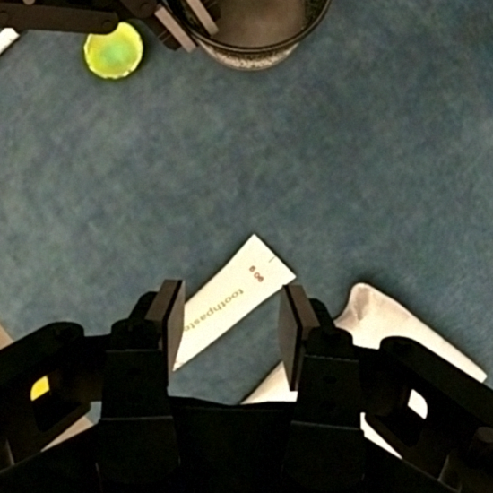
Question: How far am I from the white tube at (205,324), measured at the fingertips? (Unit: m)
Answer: 0.238

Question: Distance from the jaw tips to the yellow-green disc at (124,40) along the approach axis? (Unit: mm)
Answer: 222

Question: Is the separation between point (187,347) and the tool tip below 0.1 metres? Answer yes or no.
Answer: no

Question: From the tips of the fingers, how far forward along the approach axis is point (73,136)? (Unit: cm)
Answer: 23.1

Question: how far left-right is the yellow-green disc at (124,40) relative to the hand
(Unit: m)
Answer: left by 0.092

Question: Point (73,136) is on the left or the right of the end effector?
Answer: left

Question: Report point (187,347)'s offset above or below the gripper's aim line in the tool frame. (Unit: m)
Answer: down by 0.129

